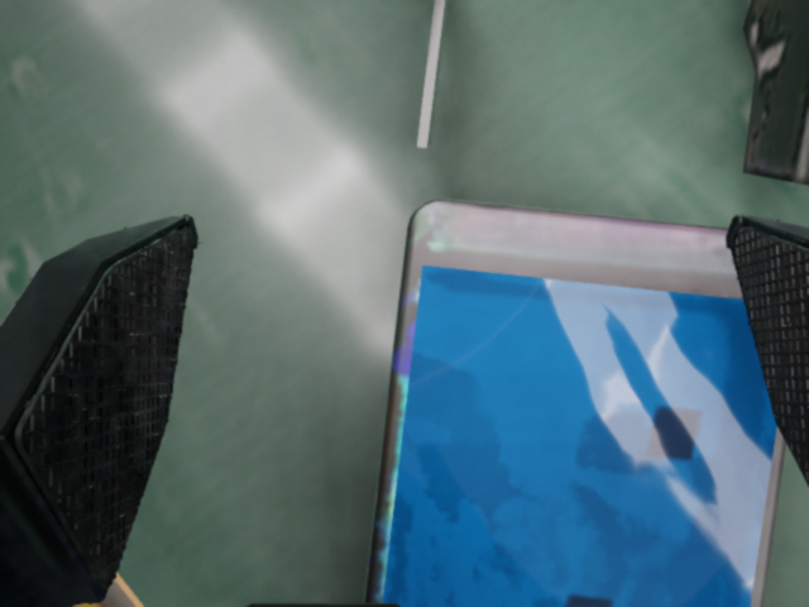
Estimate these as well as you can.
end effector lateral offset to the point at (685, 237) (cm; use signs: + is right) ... +5
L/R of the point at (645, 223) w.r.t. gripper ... right
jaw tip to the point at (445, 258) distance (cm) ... 2
